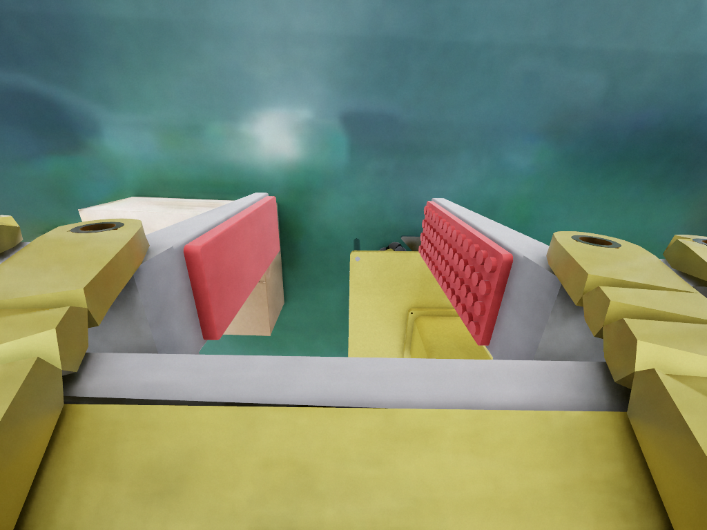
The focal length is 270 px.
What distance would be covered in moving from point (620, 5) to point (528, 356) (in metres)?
1.168

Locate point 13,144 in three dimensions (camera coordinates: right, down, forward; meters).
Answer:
(-1.035, -0.367, 0.836)

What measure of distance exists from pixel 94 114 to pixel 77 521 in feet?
3.871

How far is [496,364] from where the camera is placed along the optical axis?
0.024 m

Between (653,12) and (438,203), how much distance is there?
3.847 ft

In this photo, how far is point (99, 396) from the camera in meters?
0.020

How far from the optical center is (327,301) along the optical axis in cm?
106.4

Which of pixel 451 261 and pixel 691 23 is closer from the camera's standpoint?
pixel 451 261

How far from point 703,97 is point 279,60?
1.224 m

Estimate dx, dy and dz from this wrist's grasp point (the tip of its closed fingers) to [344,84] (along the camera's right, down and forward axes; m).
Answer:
(-0.023, -0.497, 0.672)

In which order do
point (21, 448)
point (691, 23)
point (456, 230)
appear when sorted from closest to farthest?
point (21, 448), point (456, 230), point (691, 23)

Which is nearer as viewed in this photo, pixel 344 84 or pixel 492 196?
pixel 344 84

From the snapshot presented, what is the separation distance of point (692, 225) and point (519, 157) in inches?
27.10

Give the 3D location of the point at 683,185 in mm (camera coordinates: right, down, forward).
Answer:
(1079, -260, 897)

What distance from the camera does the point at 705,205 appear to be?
924 millimetres

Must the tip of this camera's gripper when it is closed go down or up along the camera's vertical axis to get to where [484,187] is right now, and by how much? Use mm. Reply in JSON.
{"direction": "up", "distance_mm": 238}

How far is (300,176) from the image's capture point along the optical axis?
2.881 feet

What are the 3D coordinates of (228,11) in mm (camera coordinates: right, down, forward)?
(-326, -659, 714)

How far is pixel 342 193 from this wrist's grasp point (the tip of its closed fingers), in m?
0.823

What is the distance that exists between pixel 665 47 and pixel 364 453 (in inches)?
50.30

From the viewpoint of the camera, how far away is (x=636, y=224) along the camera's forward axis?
37.36 inches

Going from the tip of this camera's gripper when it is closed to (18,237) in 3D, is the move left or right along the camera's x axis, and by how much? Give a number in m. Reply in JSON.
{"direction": "left", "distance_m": 0.052}

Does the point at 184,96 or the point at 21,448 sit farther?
the point at 184,96

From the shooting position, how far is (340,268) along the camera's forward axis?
1007 mm

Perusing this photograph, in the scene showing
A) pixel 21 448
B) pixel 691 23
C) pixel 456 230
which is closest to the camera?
pixel 21 448

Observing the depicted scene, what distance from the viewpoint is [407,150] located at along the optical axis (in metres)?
0.850

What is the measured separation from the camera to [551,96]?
795 millimetres
